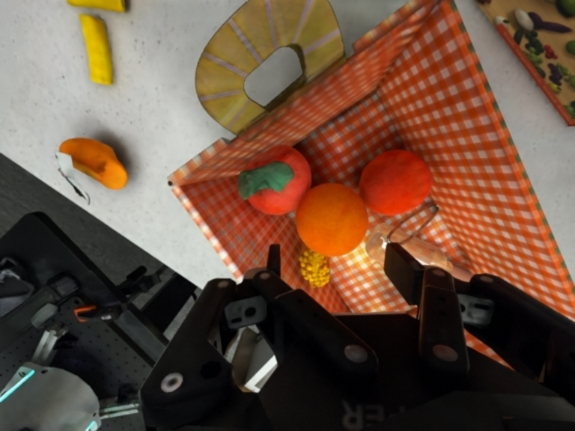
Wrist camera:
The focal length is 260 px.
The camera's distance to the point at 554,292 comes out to 170 mm.
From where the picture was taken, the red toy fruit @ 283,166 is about 190 mm away.
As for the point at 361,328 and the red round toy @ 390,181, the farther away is the red round toy @ 390,181.
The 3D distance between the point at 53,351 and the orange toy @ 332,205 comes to 657 mm.
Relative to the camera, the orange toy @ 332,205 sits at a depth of 187 mm.
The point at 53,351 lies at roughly 514 mm from the camera.
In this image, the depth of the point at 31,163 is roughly 277 mm.
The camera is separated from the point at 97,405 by 494 mm.
